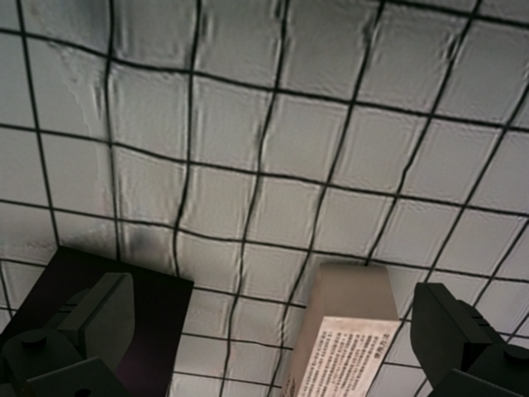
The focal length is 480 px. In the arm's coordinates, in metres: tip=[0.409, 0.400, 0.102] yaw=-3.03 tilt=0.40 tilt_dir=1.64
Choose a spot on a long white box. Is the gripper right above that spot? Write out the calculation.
Long white box: at (356, 333)
Going straight down, the gripper lands at: (278, 136)
Error right in the picture ~ 0.046 m
Error up in the picture ~ -0.098 m
Picture right, in the arm's axes = (cos(yaw), sin(yaw)) = (cos(-3.03), sin(-3.03)) = (-0.994, -0.111)
Picture up, in the arm's axes = (-sin(yaw), cos(yaw)) = (0.111, -0.994)
Move = error right * picture right + error up * picture up = 0.046 * (-0.994, -0.111) + (-0.098) * (0.111, -0.994) = (-0.057, 0.092) m
Target = tip + move = (0.409, 0.400) + (-0.057, 0.092) = (0.352, 0.492) m
Length of the move = sqrt((-0.057)**2 + 0.092**2) = 0.108 m
Lined up (within 0.02 m)? 0.108 >= 0.02, so no
